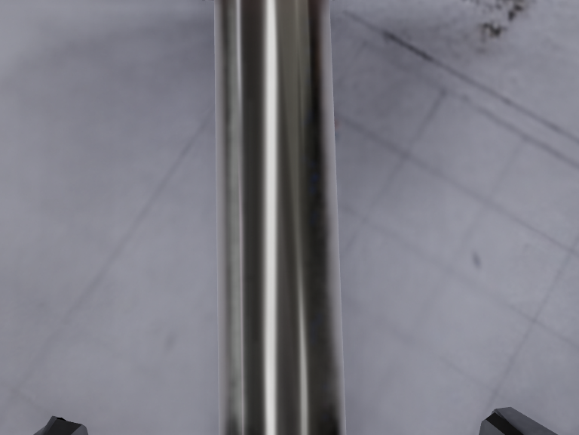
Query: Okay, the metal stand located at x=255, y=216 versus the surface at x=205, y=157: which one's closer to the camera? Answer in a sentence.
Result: Of the metal stand located at x=255, y=216 and the surface at x=205, y=157, the shallower in depth is the metal stand located at x=255, y=216.
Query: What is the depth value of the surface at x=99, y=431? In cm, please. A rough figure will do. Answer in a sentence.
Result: Seen from the camera, the surface at x=99, y=431 lies at a depth of 20 cm.
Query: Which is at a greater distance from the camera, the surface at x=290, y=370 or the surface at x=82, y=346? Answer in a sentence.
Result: Measured from the camera, the farther of the surface at x=290, y=370 and the surface at x=82, y=346 is the surface at x=82, y=346.
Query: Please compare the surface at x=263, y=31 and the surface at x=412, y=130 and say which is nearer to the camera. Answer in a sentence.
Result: Looking at the surface at x=263, y=31 and the surface at x=412, y=130, the camera sits closer to the surface at x=263, y=31.
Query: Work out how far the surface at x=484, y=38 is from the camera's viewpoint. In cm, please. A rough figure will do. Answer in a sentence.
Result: The range from the camera to the surface at x=484, y=38 is 23 cm.
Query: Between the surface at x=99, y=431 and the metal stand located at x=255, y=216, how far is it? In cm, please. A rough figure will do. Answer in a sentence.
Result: The straight-line distance between the metal stand located at x=255, y=216 and the surface at x=99, y=431 is 9 cm.
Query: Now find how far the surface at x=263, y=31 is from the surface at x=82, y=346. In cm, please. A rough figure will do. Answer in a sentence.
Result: The distance separating the surface at x=82, y=346 and the surface at x=263, y=31 is roughly 10 cm.
